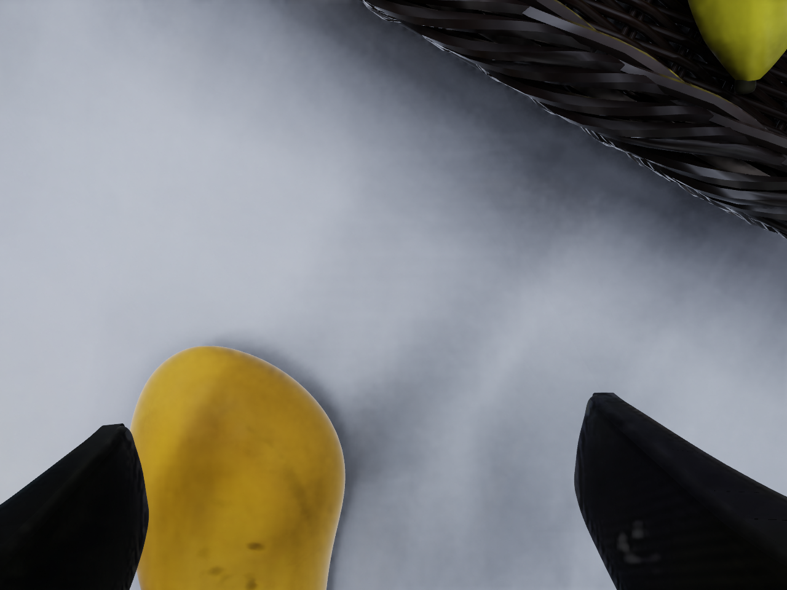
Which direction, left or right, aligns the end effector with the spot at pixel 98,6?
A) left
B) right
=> A
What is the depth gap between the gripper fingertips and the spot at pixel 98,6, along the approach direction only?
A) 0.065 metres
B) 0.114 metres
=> B
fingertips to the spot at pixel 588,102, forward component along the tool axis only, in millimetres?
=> 14 millimetres.
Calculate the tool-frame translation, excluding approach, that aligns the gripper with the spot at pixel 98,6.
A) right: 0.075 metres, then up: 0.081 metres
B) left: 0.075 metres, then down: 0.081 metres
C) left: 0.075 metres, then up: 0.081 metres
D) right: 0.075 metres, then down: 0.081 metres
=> C
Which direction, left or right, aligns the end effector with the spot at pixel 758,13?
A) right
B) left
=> A
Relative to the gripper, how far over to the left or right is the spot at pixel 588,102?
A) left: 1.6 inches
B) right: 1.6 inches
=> B
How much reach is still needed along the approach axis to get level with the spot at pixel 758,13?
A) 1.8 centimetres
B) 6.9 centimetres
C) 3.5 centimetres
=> B
